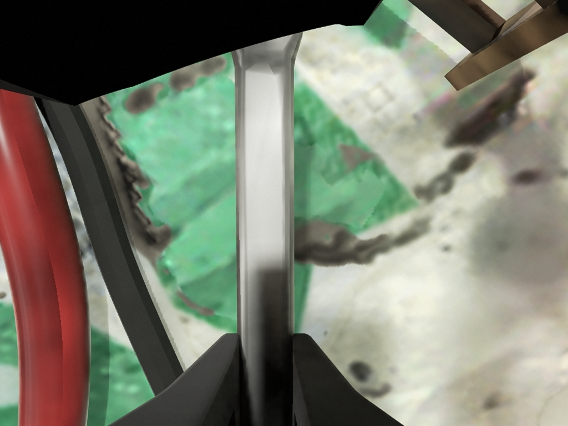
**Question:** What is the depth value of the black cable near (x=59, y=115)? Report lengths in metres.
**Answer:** roughly 0.167 m

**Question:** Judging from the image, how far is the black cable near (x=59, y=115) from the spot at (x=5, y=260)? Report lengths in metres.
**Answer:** roughly 0.038 m

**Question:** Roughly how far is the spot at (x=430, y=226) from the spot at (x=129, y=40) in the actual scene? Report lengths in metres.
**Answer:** roughly 0.165 m

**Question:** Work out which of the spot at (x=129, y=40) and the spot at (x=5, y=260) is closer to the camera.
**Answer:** the spot at (x=129, y=40)

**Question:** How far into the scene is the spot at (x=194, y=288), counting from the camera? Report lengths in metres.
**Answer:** roughly 0.179 m

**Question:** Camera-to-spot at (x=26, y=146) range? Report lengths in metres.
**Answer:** roughly 0.154 m

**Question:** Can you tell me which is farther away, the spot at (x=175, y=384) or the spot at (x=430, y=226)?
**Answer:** the spot at (x=430, y=226)

